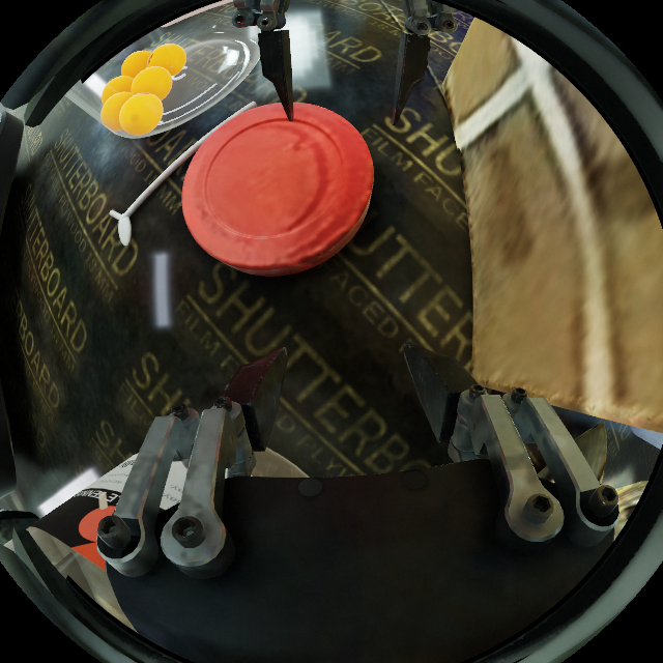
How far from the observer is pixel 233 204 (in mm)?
152

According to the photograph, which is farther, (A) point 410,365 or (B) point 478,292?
(B) point 478,292

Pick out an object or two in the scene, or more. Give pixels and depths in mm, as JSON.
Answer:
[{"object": "red jar lid", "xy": [306, 204], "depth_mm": 151}, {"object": "white stick", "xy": [125, 225], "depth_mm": 170}]

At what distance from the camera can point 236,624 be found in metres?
0.021

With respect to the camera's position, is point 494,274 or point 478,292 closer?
point 494,274

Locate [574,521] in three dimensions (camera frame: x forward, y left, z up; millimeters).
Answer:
(25, -39, -30)

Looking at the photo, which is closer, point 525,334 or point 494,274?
point 525,334

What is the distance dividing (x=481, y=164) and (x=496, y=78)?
0.062 meters

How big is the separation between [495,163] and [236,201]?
0.525ft

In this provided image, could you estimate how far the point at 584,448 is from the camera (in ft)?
0.486

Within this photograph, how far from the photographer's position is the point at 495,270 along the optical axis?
0.142 m

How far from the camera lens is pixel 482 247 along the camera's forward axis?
155 mm

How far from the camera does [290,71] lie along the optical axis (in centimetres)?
10.7

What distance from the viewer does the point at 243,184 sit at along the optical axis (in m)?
0.152

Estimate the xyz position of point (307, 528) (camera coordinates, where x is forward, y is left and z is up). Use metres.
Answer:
(0.038, 0.004, -0.033)

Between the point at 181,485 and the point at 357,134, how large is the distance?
219mm

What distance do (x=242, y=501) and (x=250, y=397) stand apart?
4.1cm

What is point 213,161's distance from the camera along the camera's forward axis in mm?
151
